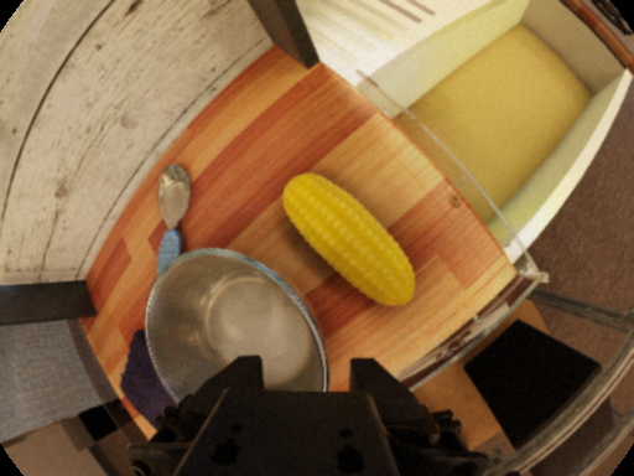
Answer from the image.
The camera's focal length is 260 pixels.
(1) What is the direct line distance between the spoon at [170, 187] and the yellow corn cob at [317, 211]? Use millimeters. Leave out the unit.
Solution: 131
(2) What is the direct line distance between pixel [250, 207] and pixel [356, 319]? Use millimeters. Leave out the unit.
Solution: 97
(3) What is the direct line distance between pixel [359, 198] and pixel [296, 91]? Use millimeters. Leave out the unit.
Solution: 91
(4) What is the direct line distance between pixel [592, 264] and pixel [456, 372]? Use millimeters. Leave out the unit.
Solution: 618
